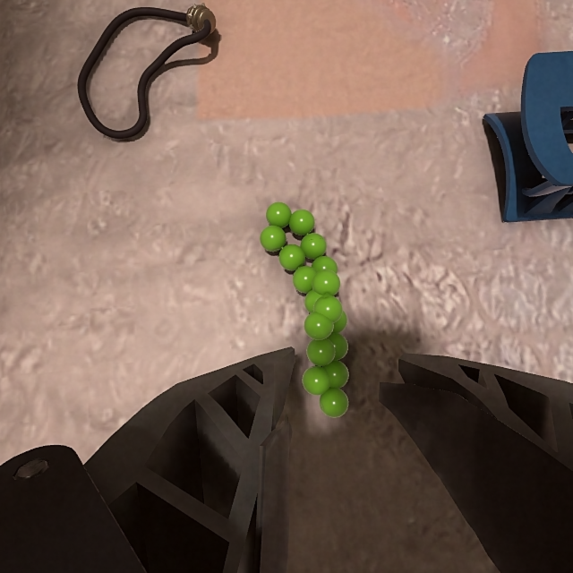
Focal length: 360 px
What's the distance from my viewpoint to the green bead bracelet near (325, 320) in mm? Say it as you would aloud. one hundred nineteen millimetres
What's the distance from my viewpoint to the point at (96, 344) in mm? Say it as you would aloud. one hundred thirty-six millimetres
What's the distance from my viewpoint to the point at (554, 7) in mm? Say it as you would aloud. one hundred sixty-six millimetres
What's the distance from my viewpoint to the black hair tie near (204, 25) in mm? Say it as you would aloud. one hundred forty-nine millimetres
